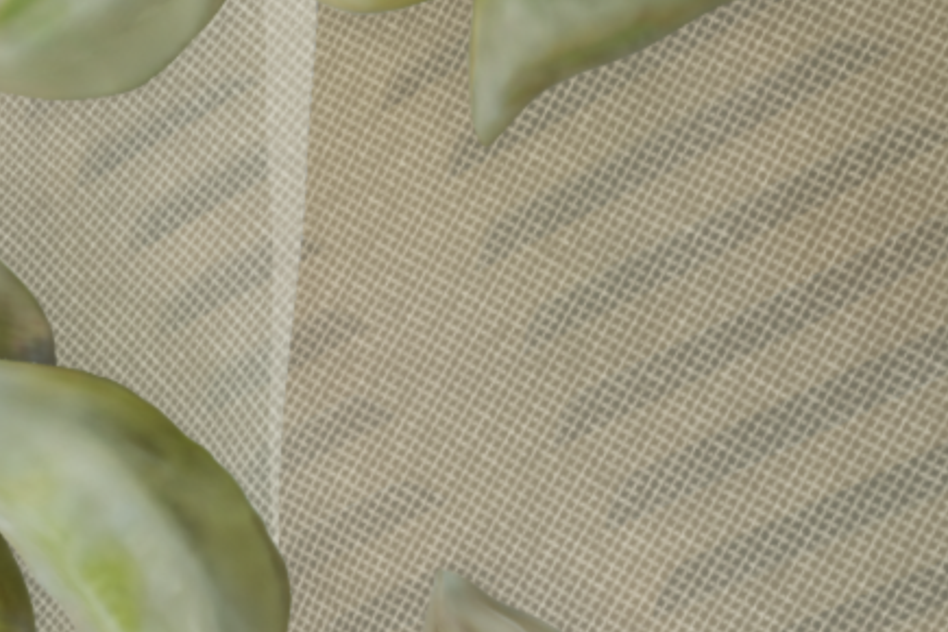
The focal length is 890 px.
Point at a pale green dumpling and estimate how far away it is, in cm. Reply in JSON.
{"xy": [46, 447], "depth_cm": 11.2}
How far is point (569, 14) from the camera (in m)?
0.11
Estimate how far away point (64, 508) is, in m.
0.11
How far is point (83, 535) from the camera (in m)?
0.11
